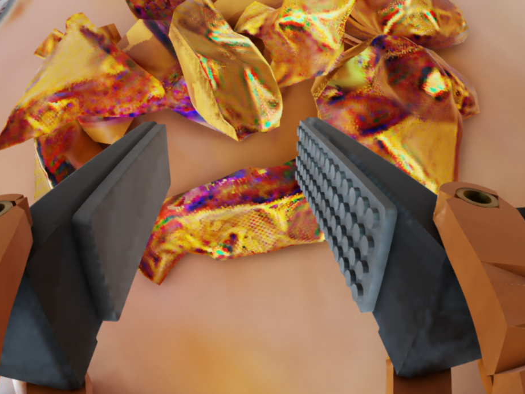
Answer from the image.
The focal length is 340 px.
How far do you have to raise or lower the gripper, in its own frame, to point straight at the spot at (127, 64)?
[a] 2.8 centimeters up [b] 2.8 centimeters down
a
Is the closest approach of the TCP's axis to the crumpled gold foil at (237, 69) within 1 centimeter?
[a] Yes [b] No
b
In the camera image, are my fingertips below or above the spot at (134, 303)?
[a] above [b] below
a
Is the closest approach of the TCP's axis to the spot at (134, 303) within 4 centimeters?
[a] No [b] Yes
a
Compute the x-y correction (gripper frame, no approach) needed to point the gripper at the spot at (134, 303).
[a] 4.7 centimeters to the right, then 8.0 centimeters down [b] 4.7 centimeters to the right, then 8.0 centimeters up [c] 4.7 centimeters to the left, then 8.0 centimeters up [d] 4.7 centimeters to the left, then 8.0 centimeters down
d
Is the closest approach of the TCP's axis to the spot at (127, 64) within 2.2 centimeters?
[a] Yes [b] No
b
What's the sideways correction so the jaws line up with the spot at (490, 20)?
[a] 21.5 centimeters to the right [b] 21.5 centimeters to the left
a
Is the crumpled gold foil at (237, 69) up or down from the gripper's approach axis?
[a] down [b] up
b
